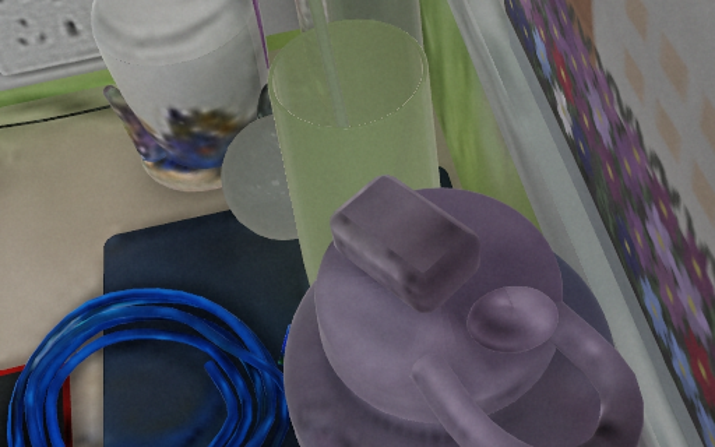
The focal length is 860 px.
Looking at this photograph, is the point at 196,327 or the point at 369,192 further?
the point at 196,327

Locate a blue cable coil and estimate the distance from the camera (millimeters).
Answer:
(273, 379), 467 millimeters

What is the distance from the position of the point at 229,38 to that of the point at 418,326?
0.288 meters

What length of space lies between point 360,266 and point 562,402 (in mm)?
74

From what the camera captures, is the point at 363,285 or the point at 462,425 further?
the point at 363,285

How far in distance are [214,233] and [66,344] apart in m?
0.112

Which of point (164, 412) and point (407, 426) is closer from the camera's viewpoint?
point (407, 426)

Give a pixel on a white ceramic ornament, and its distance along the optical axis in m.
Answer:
[208,178], 0.565 m

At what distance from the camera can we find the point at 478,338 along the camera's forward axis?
240 millimetres

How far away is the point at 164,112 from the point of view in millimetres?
514

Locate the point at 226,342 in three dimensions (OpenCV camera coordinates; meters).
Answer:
(-0.073, 0.066, 0.480)

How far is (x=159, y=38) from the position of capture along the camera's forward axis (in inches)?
18.72

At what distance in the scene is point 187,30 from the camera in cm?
47.6

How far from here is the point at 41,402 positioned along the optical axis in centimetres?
48.1

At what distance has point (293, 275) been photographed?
0.522 meters

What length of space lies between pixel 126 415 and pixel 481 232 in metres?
0.286

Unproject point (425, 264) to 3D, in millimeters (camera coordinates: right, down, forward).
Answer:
(19, 11, 239)

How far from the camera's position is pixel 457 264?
24.2cm

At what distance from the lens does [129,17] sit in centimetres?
47.7
